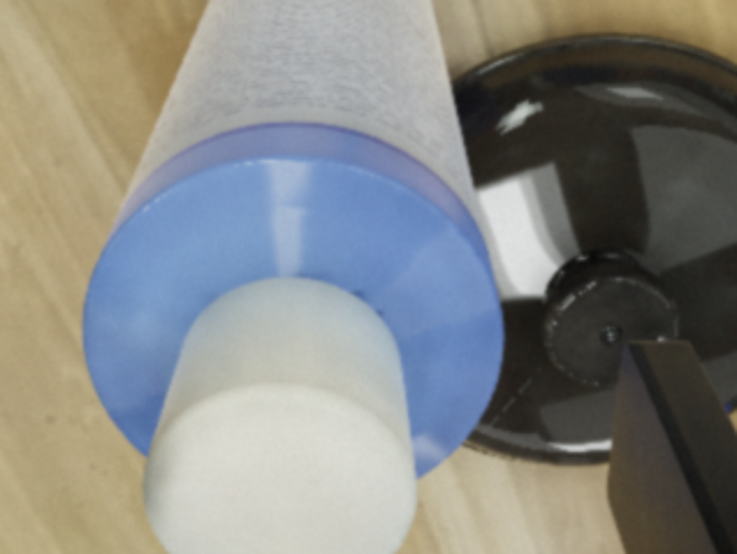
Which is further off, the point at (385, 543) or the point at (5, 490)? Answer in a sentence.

Between the point at (385, 543) and the point at (5, 490), the one lying at greater depth is the point at (5, 490).

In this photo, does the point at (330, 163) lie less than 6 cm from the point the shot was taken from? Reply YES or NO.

NO

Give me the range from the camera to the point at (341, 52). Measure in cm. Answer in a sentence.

The picture puts the point at (341, 52) at a depth of 15.5 cm.

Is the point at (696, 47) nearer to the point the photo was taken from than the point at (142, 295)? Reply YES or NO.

NO

